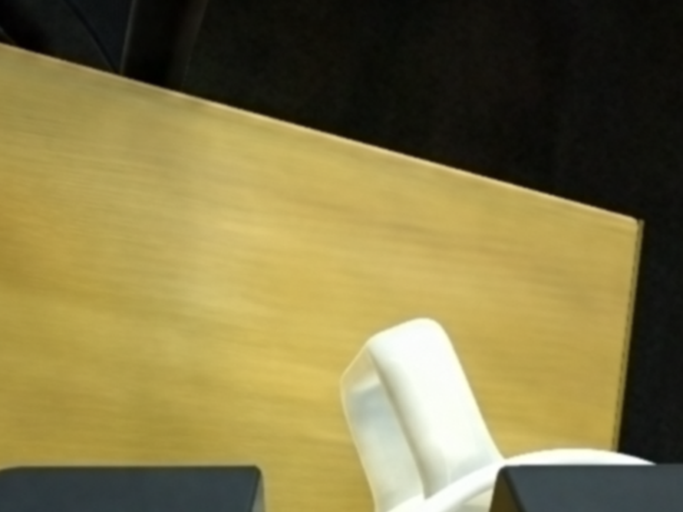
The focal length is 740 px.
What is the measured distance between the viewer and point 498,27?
3.895 ft

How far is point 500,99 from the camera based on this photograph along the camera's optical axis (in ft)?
3.798

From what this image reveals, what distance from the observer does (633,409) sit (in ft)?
3.538

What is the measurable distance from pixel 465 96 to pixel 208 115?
3.000 ft

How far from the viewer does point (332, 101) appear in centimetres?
110.5

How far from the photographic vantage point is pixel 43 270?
0.262 meters

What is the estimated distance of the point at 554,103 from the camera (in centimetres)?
117.4

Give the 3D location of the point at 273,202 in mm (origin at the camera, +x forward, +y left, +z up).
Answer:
(283, 25, 20)

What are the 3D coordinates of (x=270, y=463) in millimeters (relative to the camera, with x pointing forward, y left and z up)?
(260, 25, -74)

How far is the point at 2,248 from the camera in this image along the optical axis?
26.1 cm

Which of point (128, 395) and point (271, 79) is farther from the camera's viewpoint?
point (271, 79)

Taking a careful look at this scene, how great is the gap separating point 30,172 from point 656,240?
1069 millimetres

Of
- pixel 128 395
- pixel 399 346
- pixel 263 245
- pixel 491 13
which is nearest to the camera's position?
pixel 399 346

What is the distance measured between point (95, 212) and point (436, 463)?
0.582 feet

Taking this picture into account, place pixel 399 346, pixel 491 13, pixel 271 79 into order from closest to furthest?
pixel 399 346 → pixel 271 79 → pixel 491 13

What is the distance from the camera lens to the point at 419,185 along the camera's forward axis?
29.5 cm

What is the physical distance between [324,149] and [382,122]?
32.98 inches

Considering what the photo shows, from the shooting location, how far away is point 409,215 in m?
0.292

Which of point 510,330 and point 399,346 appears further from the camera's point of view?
point 510,330

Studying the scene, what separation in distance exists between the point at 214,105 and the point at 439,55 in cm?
92.5

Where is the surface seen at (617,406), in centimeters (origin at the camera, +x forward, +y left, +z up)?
(28.9, -11.0, -6.0)

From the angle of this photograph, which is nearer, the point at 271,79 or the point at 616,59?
the point at 271,79

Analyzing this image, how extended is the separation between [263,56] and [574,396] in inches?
35.72
